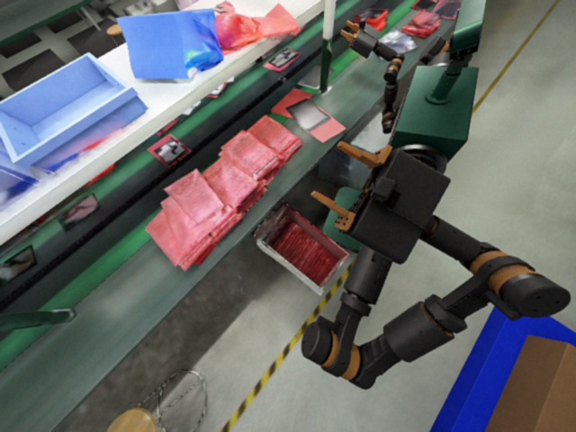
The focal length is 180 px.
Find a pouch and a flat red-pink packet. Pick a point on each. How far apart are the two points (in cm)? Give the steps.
Pouch: at (224, 184), depth ≈ 94.6 cm
Flat red-pink packet: at (150, 148), depth ≈ 128.2 cm
Offset in the image plane ≈ 72.0 cm
Depth offset = 128.2 − 94.6 = 33.6 cm
Total distance = √(offset in the image plane² + depth offset²) = √(72.0² + 33.6²) = 79.5 cm
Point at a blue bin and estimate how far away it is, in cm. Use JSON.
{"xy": [63, 97], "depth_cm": 74.1}
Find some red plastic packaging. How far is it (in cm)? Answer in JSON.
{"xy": [251, 31], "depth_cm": 76.5}
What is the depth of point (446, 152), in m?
0.510
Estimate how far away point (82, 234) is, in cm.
107.2
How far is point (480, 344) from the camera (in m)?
1.226
